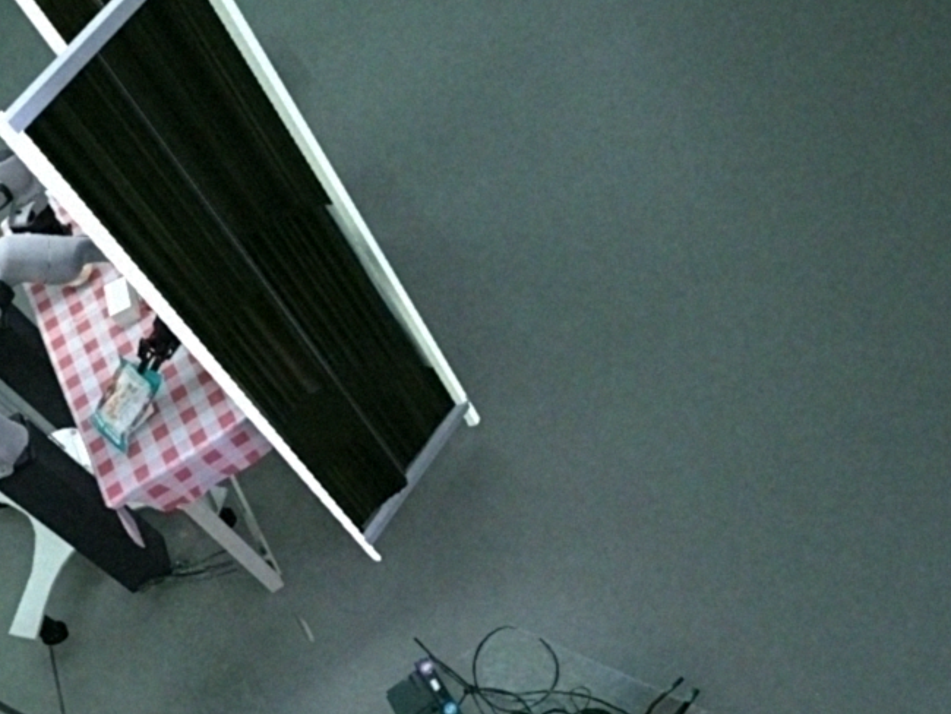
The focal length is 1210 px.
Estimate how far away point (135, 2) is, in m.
2.13
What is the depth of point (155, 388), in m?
2.98
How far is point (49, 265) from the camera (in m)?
2.69
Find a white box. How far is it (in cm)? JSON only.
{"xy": [117, 296], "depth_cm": 323.0}
